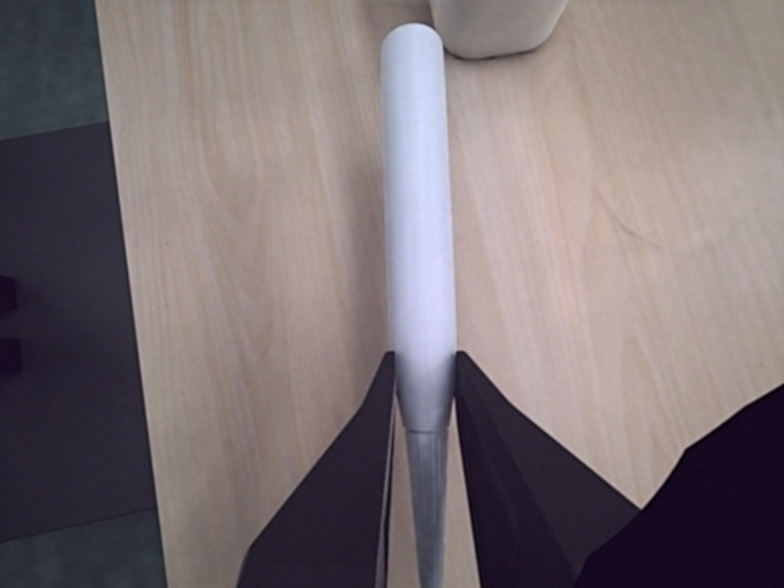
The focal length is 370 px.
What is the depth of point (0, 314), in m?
0.555
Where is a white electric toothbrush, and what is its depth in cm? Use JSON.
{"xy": [405, 171], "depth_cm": 12.8}
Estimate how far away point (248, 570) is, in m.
0.051
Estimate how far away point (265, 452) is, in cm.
18.6
